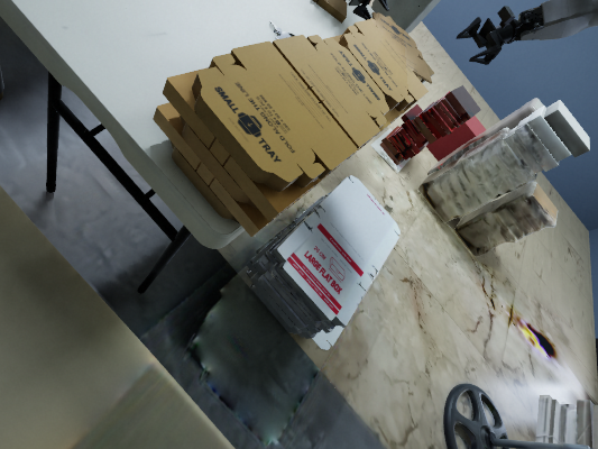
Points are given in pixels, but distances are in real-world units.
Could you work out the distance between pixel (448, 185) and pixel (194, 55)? About 2.012 m.
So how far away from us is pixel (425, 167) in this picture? Its depth is about 2.640 m.
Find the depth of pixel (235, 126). Somewhere near 0.467 m.
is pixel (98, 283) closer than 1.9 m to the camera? Yes
